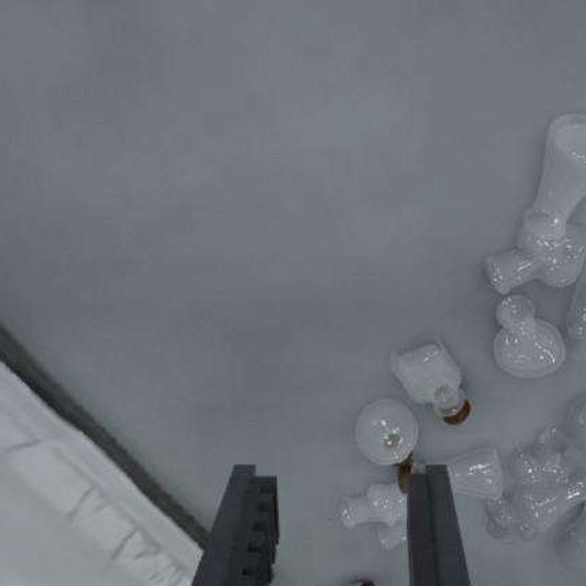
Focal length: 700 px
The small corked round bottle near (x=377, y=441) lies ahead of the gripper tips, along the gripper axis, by 7 centimeters.
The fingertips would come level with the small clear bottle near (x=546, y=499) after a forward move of 9 centimeters.
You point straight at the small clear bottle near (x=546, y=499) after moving 6 centimeters right and 8 centimeters down.
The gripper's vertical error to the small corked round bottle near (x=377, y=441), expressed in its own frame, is 4 centimeters down.
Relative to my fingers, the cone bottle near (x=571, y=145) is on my right.
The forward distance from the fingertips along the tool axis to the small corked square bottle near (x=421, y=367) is 7 centimeters.
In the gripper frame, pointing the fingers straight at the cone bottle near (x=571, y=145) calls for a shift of 4 centimeters right and 5 centimeters up.
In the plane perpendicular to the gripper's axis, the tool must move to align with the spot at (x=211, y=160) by 3 centimeters left and 5 centimeters up.
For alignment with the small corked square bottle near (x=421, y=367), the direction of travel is right.
